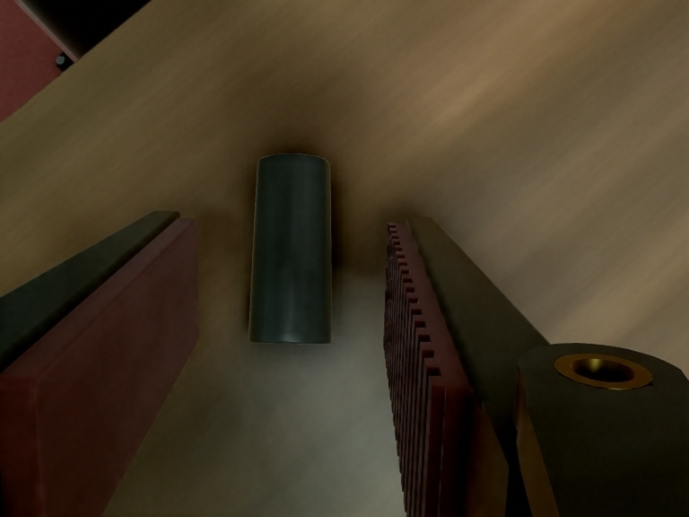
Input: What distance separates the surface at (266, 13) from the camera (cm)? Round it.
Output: 17cm
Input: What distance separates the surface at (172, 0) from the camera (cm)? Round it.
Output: 17cm
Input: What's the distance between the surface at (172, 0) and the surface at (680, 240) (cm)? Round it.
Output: 12cm
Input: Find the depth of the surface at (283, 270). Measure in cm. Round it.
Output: 15cm
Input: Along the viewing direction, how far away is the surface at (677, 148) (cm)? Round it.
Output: 17cm
